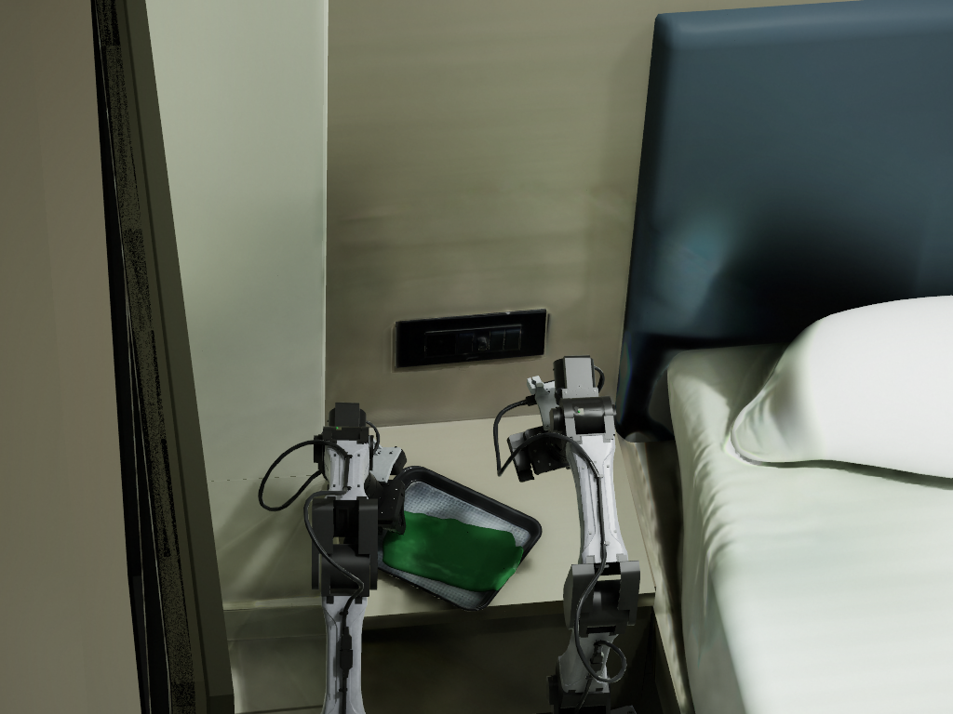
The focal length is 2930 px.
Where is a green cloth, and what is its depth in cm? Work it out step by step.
Location: (430, 546)
Edge pixels: (384, 536), (517, 567)
Size in the image = sqrt((517 - 384)^2 + (567 - 536)^2) = 137 px
True size: about 21.2 cm
Depth = focal length * true size / size in the image = 2930 * 21.2 / 137 = 453.4 cm
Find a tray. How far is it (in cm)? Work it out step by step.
Location: (418, 492)
Edge pixels: (395, 476), (534, 546)
Size in the image = sqrt((534 - 395)^2 + (546 - 476)^2) = 156 px
True size: about 25.0 cm
Depth = focal length * true size / size in the image = 2930 * 25.0 / 156 = 469.6 cm
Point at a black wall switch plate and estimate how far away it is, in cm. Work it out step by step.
Location: (513, 343)
Edge pixels: (395, 344), (545, 331)
Size in the image = sqrt((545 - 395)^2 + (344 - 331)^2) = 151 px
True size: about 23.2 cm
Depth = focal length * true size / size in the image = 2930 * 23.2 / 151 = 450.2 cm
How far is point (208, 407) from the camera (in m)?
4.404
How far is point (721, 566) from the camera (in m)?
4.214
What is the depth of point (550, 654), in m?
4.483
